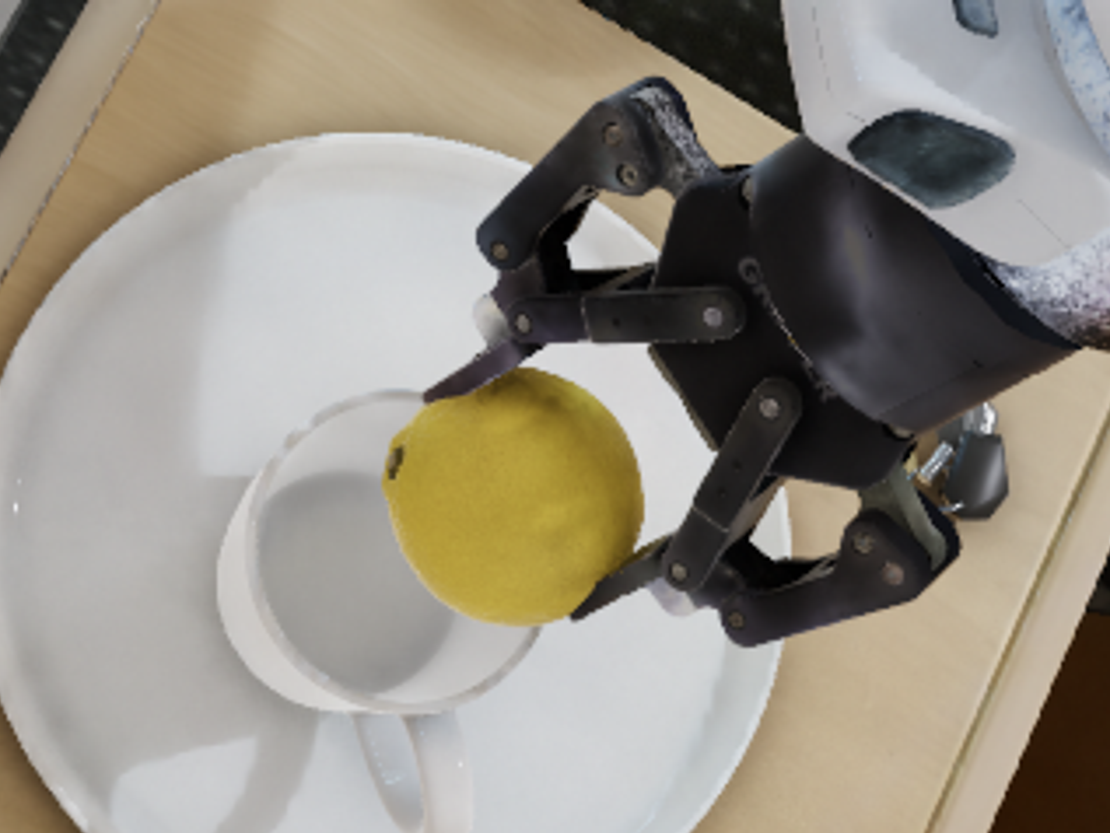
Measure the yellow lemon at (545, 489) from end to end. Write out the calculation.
True span ≈ 6.5 cm
Edges: (403, 550), (633, 453)
Span in the image = √((633 − 403)² + (550 − 453)²) = 250 px
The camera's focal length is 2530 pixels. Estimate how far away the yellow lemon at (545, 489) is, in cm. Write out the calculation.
Depth = focal length × true span / span in the image = 2530 × 6.5 / 250 = 65.8 cm
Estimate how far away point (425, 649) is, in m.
0.803
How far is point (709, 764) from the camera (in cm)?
82.6
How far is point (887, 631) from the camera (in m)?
0.867
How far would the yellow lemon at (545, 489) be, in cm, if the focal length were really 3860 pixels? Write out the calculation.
Depth = focal length × true span / span in the image = 3860 × 6.5 / 250 = 100.4 cm
